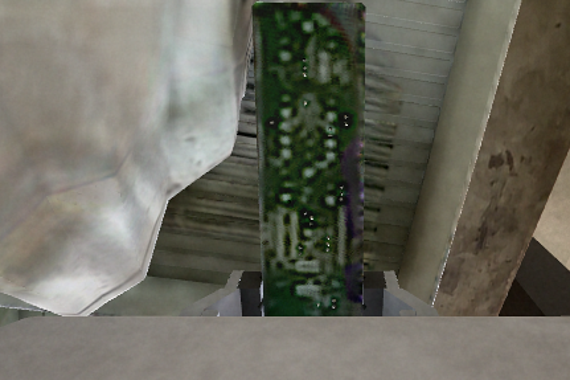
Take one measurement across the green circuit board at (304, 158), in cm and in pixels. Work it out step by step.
True span ≈ 4.2 cm
Edges: (257, 158), (363, 158)
Span in the image = 363 - 257 = 106 px
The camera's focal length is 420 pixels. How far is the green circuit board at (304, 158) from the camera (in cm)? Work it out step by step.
Distance = focal length · true span / span in the image = 420 · 4.2 / 106 = 16.6 cm
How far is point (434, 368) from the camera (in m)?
0.114
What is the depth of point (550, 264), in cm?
85.1
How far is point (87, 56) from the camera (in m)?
0.113
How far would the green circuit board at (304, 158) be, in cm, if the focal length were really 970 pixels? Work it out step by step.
Distance = focal length · true span / span in the image = 970 · 4.2 / 106 = 38.4 cm
